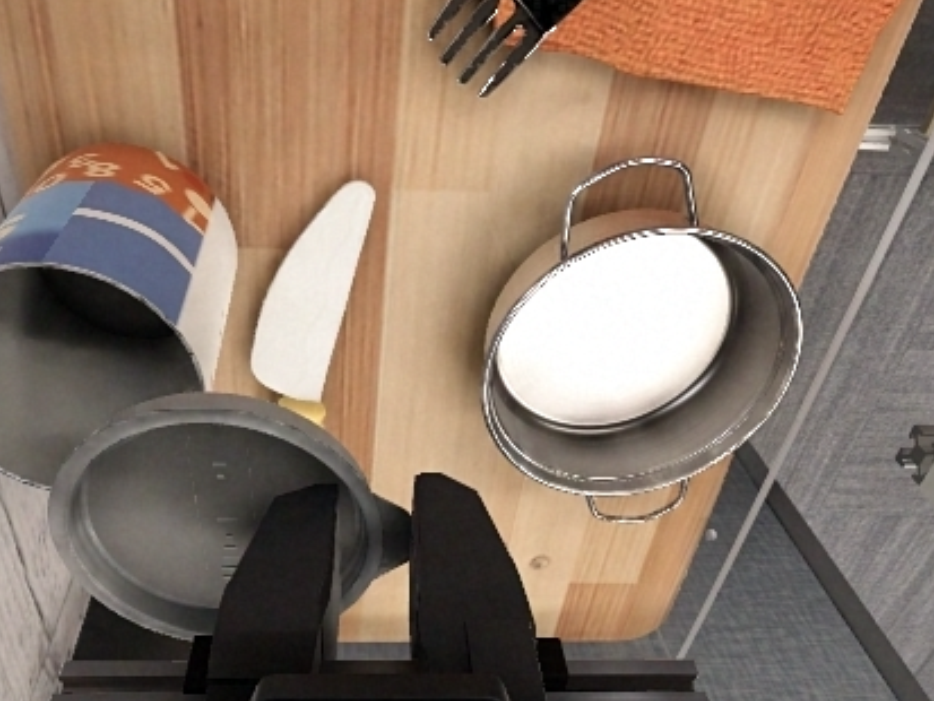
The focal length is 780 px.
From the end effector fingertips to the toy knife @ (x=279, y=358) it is 114 millimetres.
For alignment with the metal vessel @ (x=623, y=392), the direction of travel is right.
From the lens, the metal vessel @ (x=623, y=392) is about 279 millimetres away.
